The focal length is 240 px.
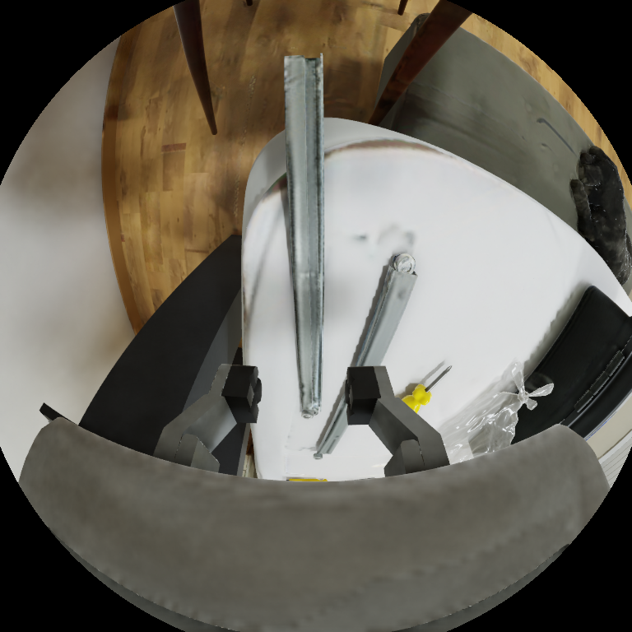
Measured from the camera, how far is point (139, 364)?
270 millimetres

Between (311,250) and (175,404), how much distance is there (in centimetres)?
24.6

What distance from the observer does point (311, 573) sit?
0.083 ft

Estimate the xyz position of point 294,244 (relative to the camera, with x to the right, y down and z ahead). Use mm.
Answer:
(-13, -43, 139)

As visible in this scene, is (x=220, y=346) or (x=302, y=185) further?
(x=220, y=346)

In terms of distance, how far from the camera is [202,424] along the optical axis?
0.213 feet

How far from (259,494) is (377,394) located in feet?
0.160

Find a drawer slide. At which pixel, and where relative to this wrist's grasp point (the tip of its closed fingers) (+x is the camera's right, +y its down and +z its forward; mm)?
(372, 345), offset (50, -1, 86)

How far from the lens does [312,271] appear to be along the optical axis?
6.04 inches

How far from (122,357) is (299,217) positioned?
339mm

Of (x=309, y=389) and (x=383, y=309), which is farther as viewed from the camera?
(x=309, y=389)

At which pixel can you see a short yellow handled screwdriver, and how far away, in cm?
[425,397], 21.1 cm

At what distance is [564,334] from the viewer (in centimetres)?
18.4

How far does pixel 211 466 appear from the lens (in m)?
0.061

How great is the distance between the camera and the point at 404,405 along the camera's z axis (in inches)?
2.72

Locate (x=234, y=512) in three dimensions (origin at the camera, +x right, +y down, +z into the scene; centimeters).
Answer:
(-1.7, 4.1, 3.5)

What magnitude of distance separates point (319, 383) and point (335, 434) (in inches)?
3.65

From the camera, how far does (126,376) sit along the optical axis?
0.810 feet

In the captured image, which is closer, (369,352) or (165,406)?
(369,352)
